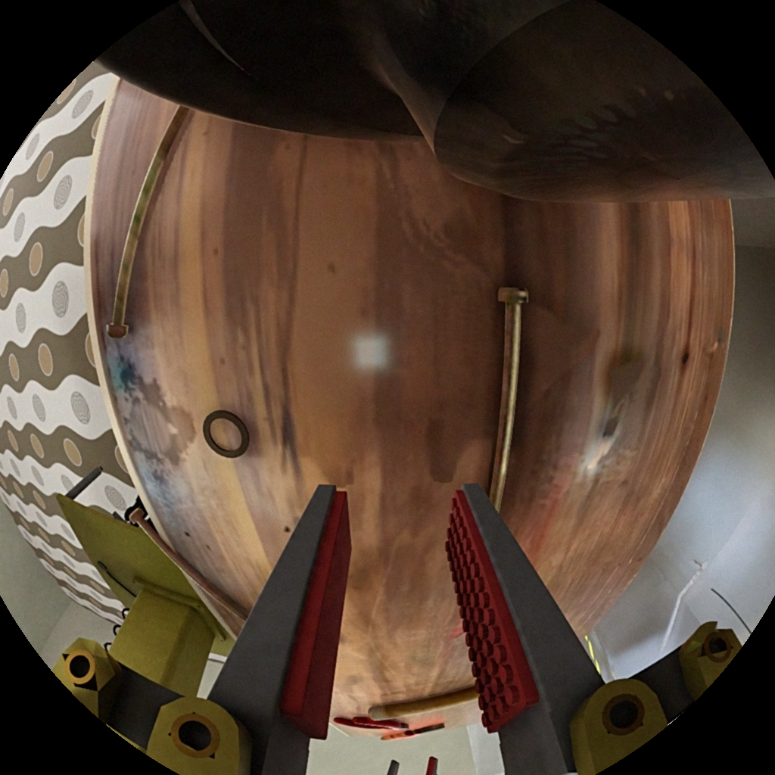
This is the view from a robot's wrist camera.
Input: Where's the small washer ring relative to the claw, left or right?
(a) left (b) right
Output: a
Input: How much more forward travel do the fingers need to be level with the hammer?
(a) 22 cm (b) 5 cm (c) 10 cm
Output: b
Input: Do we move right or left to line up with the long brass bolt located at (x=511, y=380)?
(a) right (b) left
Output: a
